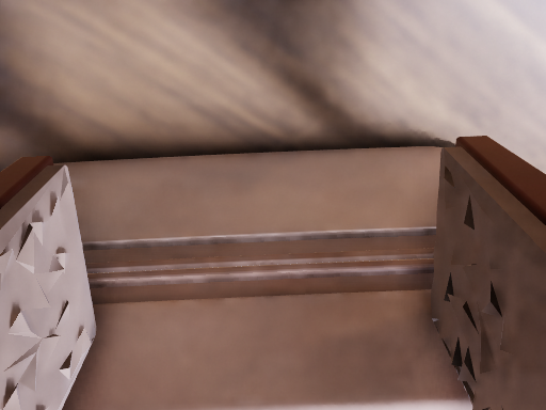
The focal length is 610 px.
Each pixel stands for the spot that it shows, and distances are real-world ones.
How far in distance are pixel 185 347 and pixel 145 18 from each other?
4.6 centimetres

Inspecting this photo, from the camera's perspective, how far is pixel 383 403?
0.223 feet

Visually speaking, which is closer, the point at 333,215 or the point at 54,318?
the point at 54,318

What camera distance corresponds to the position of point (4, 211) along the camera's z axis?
55 millimetres

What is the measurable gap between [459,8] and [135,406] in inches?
2.70

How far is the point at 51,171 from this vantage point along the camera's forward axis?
0.07 m

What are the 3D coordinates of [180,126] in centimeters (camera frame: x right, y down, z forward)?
(-1.5, -1.3, 10.0)

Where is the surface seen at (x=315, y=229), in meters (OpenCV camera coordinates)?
(0.006, 0.003, 0.088)

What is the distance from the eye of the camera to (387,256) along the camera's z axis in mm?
83

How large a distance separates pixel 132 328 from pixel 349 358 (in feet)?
0.09

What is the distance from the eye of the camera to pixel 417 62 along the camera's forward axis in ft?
0.31

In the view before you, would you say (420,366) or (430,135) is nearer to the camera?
(420,366)

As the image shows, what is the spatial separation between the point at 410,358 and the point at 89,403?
0.123ft

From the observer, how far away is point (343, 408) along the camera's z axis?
0.07m

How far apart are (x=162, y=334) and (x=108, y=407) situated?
0.035 feet

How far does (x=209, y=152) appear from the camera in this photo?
104mm

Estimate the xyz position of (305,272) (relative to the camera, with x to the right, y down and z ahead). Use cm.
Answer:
(0.4, 0.9, 8.2)

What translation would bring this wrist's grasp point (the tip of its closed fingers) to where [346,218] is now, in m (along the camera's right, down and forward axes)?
(0.012, -0.003, 0.017)

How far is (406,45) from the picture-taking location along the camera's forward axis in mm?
91

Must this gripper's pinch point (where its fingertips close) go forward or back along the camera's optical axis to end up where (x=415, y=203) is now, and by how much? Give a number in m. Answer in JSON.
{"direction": "forward", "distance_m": 0.019}

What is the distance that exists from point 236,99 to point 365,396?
0.165ft

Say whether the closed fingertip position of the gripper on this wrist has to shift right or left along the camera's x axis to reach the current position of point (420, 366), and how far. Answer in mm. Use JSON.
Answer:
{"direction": "right", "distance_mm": 19}

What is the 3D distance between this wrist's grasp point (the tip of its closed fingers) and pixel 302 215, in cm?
1.9

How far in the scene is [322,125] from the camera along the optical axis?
101mm

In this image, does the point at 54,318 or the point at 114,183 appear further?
the point at 114,183
